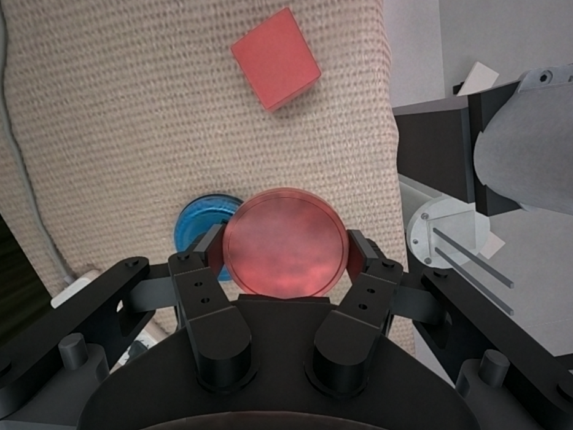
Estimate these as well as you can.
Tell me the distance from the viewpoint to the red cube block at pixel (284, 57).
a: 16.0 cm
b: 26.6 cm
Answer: b
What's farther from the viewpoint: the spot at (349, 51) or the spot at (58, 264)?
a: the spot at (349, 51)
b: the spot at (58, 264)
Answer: b
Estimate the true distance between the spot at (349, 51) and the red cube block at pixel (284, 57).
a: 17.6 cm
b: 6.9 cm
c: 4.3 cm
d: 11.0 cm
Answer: d
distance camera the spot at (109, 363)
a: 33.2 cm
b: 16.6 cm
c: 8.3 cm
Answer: c
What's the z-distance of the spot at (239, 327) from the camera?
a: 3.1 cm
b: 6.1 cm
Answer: b
